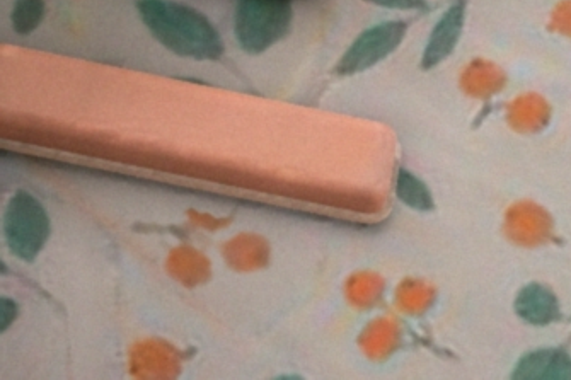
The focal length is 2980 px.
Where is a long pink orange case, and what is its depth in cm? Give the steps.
Pixel: (41, 106)
Endpoints: (182, 175), (201, 85)
Size in the image = √((201 − 182)² + (175 − 85)²) = 92 px
True size ≈ 4.4 cm
Distance = focal length × true size ÷ size in the image = 2980 × 4.4 ÷ 92 = 142.5 cm
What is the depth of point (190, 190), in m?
1.40
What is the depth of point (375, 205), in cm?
140.3
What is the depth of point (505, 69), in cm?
146.8
